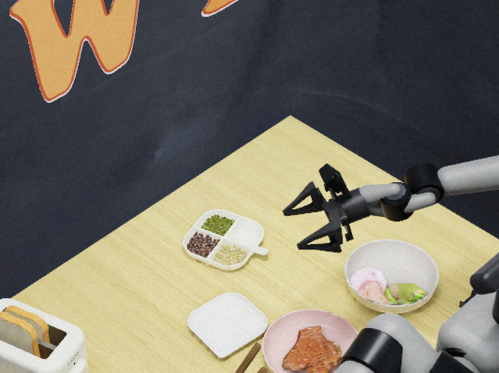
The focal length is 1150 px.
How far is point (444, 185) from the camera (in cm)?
208.1
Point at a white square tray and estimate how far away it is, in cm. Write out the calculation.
Pixel: (224, 325)
Edge pixels: (200, 339), (255, 305)
Size in the image = sqrt((255 - 200)^2 + (339 - 305)^2) = 65 px
Real size: about 14.0 cm
Depth = focal length * real size / size in the image = 1150 * 14.0 / 65 = 247.7 cm
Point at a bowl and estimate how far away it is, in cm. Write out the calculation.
Pixel: (401, 256)
Edge pixels: (344, 276), (438, 276)
Size in the image = 438 - 344 = 94 px
Real size: about 19.6 cm
Depth = focal length * real size / size in the image = 1150 * 19.6 / 94 = 239.8 cm
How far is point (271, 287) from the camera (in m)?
2.444
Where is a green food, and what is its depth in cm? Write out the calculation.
Pixel: (406, 295)
Edge pixels: (384, 294), (425, 294)
Size in the image = 425 - 384 = 41 px
Real size: about 8.5 cm
Depth = focal length * real size / size in the image = 1150 * 8.5 / 41 = 238.4 cm
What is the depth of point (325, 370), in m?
2.250
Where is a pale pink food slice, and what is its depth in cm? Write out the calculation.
Pixel: (359, 283)
Edge pixels: (350, 281), (384, 279)
Size in the image = sqrt((384 - 350)^2 + (281 - 279)^2) = 34 px
Real size: about 7.4 cm
Depth = focal length * real size / size in the image = 1150 * 7.4 / 34 = 250.3 cm
